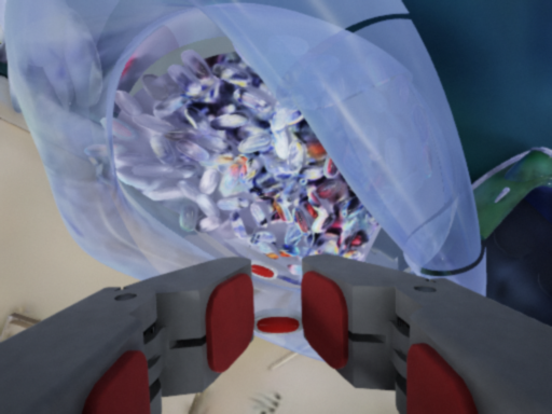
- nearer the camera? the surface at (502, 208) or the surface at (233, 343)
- the surface at (233, 343)
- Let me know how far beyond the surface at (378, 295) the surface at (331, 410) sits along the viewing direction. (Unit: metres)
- about 0.154 m
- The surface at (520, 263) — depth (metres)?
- about 0.222 m
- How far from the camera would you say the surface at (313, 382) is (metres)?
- about 0.249 m
